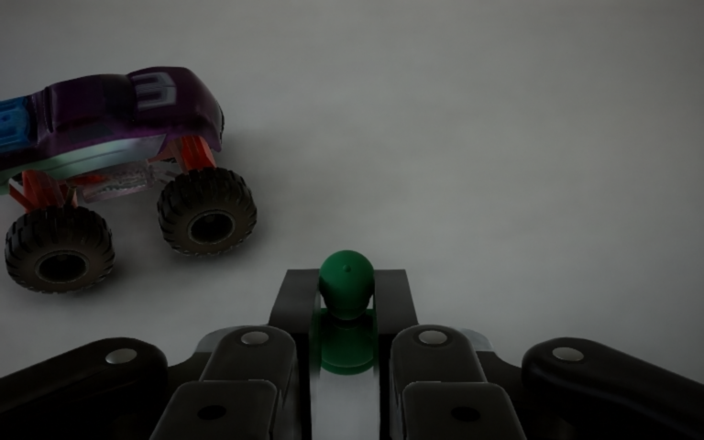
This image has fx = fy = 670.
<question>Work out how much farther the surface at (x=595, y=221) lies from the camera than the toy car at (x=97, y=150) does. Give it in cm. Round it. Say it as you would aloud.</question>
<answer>three centimetres</answer>
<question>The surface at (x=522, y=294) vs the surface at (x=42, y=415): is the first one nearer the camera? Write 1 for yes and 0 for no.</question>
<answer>0</answer>
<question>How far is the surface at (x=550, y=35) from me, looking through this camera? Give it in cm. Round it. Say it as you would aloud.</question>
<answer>twenty-seven centimetres</answer>
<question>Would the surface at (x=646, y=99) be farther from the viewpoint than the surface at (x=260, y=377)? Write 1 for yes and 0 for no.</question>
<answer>1</answer>
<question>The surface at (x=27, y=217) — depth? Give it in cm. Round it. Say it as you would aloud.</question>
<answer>seventeen centimetres</answer>
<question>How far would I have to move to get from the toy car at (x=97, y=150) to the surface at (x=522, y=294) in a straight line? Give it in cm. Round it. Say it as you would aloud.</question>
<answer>twelve centimetres</answer>
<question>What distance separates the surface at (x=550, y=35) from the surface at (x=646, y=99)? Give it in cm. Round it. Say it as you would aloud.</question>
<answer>five centimetres</answer>
